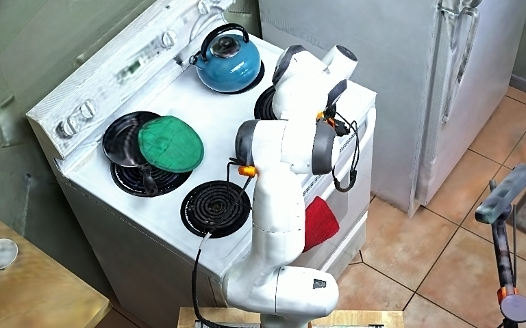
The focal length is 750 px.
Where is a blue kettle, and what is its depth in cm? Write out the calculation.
Pixel: (229, 69)
Opposite edges: (208, 34), (246, 86)
Apparent span = √((246 - 208)² + (86 - 34)²) = 64 px
Physical span ≈ 19.9 cm
Depth = focal length × physical span / apparent span = 750 × 19.9 / 64 = 233.2 cm
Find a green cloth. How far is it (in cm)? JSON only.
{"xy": [181, 145], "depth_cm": 215.7}
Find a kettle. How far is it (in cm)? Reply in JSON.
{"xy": [231, 49], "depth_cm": 224.4}
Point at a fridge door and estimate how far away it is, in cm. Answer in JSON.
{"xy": [474, 93], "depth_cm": 273.8}
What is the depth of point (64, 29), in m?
2.099
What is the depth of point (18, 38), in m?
1.975
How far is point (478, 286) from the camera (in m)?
2.841
